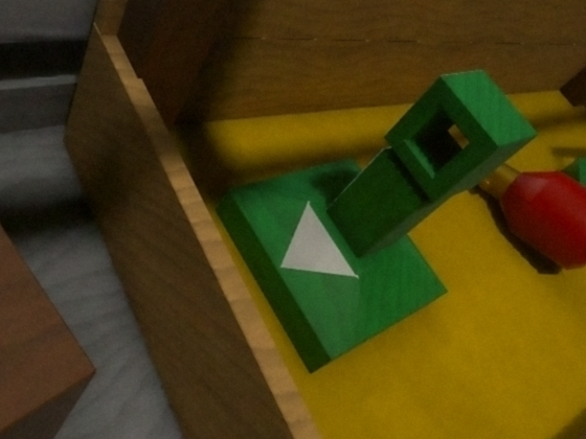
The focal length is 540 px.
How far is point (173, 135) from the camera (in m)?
0.17
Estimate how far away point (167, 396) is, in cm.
13.3
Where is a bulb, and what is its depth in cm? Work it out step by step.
Position in the image: (569, 231)
Opposite edges: (523, 241), (568, 176)
Span in pixels = sqrt((568 - 523)^2 + (241 - 176)^2) = 79 px
True span: about 3.0 cm
Distance = focal length * true span / span in pixels = 540 * 3.0 / 79 = 20.5 cm
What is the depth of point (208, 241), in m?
0.11
